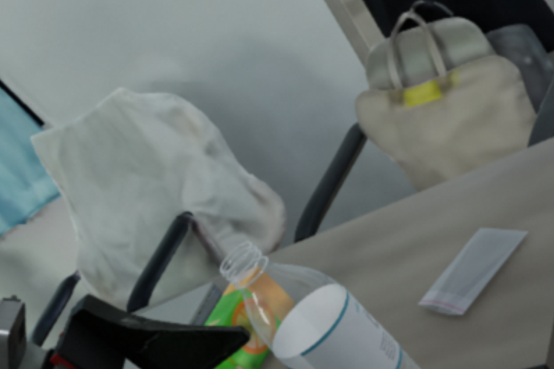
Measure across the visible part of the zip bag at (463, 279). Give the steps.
Real span: about 9.9 cm
Edge pixels: (438, 311), (503, 229)
Apparent span = sqrt((503 - 438)^2 + (311 - 229)^2) = 105 px
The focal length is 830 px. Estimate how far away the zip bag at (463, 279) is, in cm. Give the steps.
Depth = focal length * real span / apparent span = 830 * 9.9 / 105 = 78.3 cm
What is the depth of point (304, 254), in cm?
104.3
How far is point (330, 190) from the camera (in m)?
1.484
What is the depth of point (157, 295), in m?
2.182
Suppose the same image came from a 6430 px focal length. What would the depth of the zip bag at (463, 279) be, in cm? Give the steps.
Depth = focal length * real span / apparent span = 6430 * 9.9 / 105 = 606.3 cm
